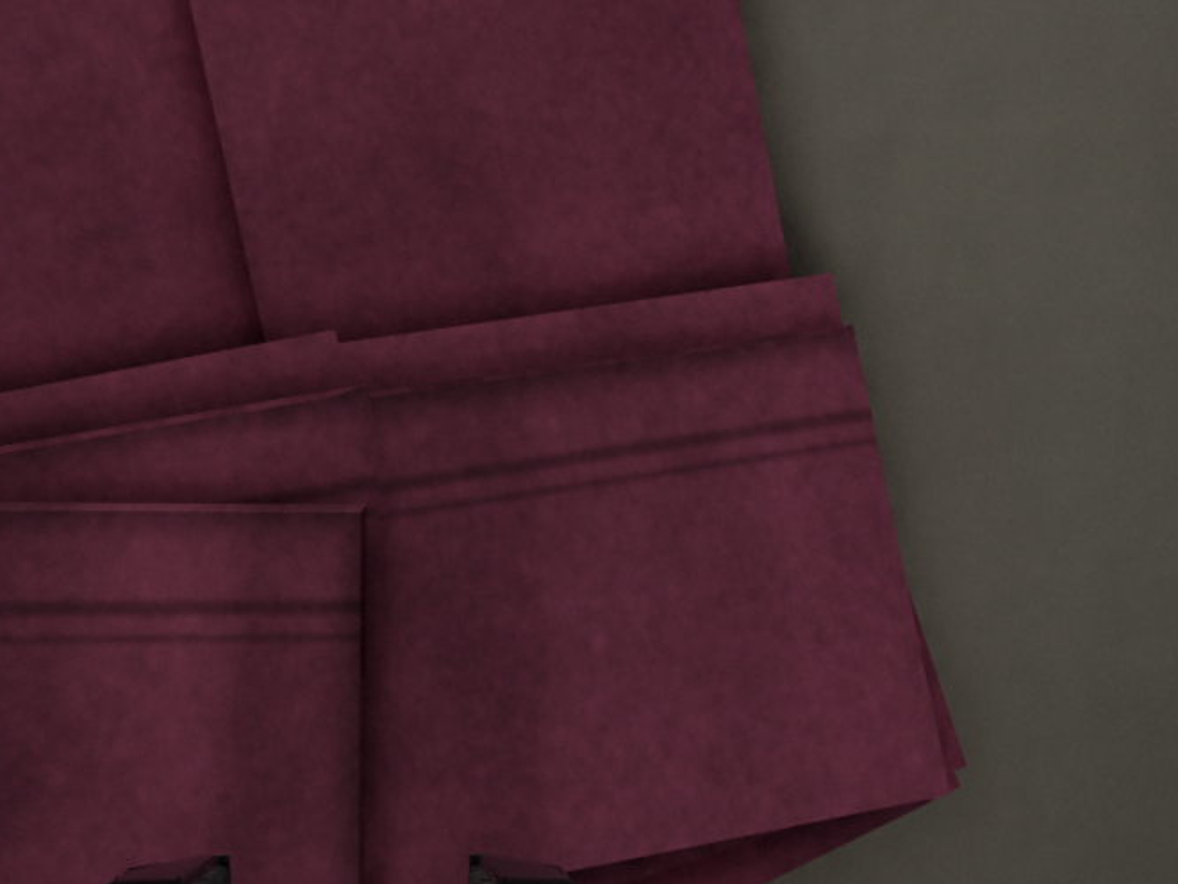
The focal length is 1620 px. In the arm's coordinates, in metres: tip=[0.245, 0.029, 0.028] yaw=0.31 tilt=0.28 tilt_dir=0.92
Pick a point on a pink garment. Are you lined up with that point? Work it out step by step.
Pink garment: at (77, 463)
Where the gripper would land: (290, 767)
Gap right in the image ~ -0.028 m
Gap up in the image ~ 0.043 m
Image right, in the arm's axes = (cos(yaw), sin(yaw)) = (cos(0.31), sin(0.31)) = (0.952, 0.305)
Image up, in the arm's axes = (-sin(yaw), cos(yaw)) = (-0.305, 0.952)
Move = gap right * image right + gap up * image up = -0.028 * (0.952, 0.305) + 0.043 * (-0.305, 0.952) = (-0.040, 0.032) m
New position = tip + move = (0.245, 0.029) + (-0.040, 0.032) = (0.205, 0.061) m
Distance to move = sqrt((-0.040)**2 + 0.032**2) = 0.051 m
Lined up (within 0.02 m)? 0.051 >= 0.02, so no
